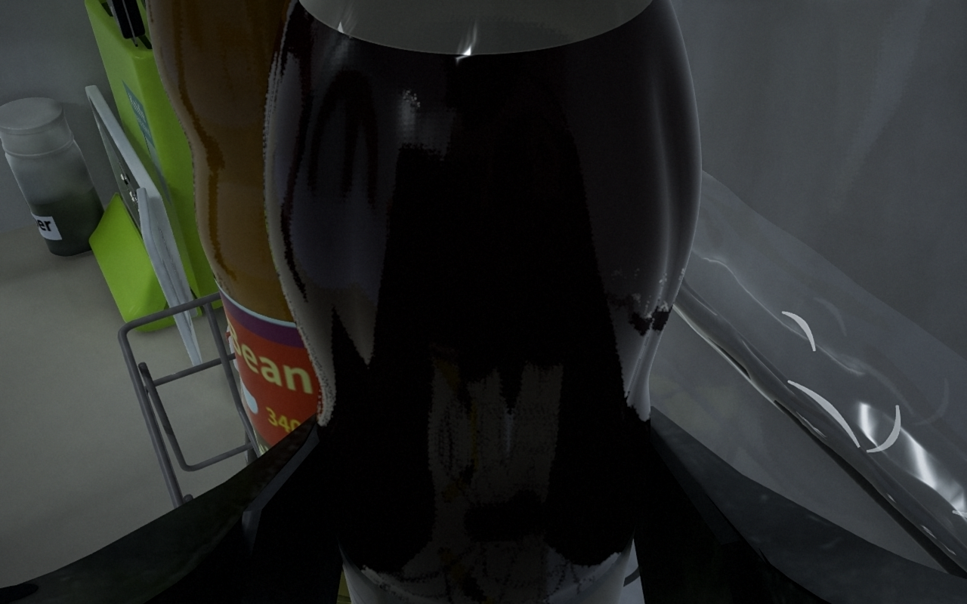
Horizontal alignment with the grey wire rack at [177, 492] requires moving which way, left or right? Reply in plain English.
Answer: The lateral correction needed for the grey wire rack at [177, 492] is to the left.
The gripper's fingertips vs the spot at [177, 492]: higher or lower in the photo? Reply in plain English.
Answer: In the photo, the gripper's fingertips appear higher than the spot at [177, 492].
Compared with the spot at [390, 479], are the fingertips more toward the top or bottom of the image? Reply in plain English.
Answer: The fingertips are nearer the top of the image than the spot at [390, 479].
